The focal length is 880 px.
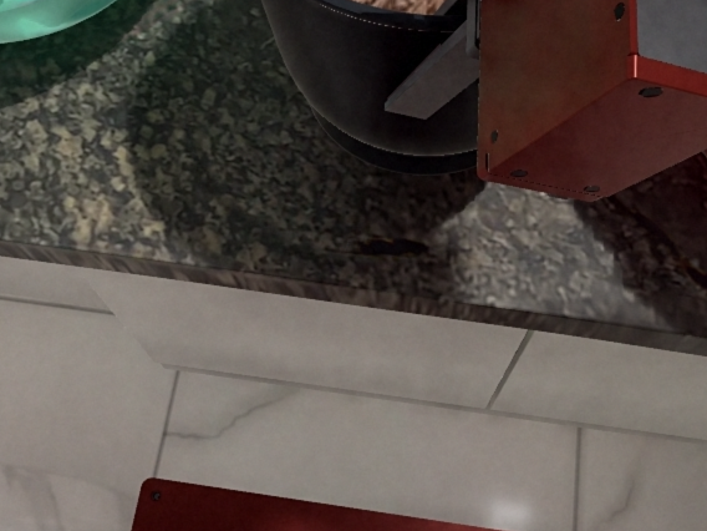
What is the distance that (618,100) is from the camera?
212mm

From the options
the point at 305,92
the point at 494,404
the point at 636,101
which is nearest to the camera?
the point at 636,101

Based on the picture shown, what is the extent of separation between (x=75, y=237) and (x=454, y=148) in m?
0.24

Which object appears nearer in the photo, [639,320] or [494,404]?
[639,320]

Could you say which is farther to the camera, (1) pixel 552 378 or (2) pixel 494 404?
(2) pixel 494 404

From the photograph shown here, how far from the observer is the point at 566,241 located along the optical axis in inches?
20.64

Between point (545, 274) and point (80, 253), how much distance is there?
0.28m

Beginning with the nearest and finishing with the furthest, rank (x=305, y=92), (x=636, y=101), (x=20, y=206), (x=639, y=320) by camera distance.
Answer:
(x=636, y=101), (x=305, y=92), (x=639, y=320), (x=20, y=206)

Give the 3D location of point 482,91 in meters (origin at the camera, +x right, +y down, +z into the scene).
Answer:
(0.040, -0.054, 0.272)

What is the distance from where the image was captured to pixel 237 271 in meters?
0.52

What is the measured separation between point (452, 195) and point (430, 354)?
0.47 metres

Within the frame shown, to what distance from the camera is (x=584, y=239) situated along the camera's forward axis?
52.4 centimetres

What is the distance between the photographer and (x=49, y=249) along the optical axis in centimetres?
53.3

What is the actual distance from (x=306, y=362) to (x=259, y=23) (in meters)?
0.58

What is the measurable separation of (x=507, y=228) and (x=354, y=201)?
0.307ft

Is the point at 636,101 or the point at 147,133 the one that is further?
the point at 147,133

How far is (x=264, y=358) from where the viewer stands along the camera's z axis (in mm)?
1107

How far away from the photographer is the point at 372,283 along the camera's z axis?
0.52m

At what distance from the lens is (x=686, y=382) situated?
0.94m

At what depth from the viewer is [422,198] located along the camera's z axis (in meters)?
0.54

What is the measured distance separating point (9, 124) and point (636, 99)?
457 millimetres

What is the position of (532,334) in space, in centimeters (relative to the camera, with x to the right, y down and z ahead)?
(17.8, 6.9, 87.9)

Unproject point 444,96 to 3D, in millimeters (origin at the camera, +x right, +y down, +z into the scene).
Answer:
(38, -71, 369)
